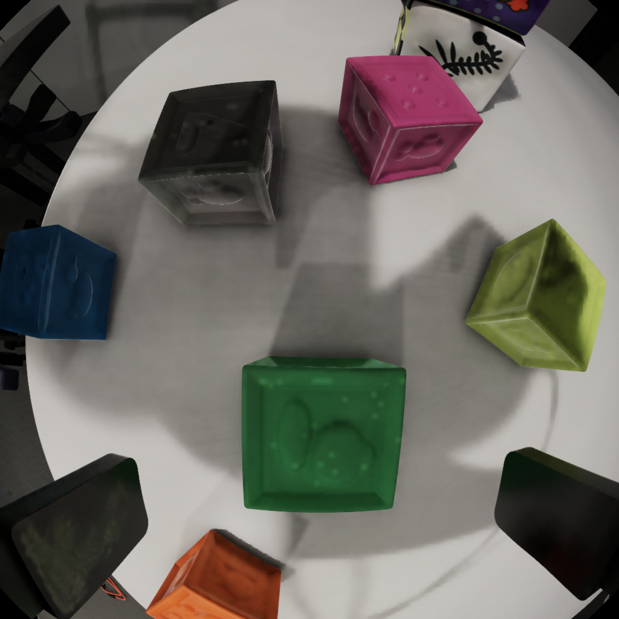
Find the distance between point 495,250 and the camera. 146 mm
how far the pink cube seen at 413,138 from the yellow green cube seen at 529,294 89 mm
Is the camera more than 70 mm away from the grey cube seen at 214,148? yes
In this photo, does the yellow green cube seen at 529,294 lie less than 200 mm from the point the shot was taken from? yes
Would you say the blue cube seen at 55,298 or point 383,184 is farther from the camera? point 383,184
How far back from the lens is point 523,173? 156 mm
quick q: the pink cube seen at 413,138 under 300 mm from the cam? yes
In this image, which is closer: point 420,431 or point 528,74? point 420,431
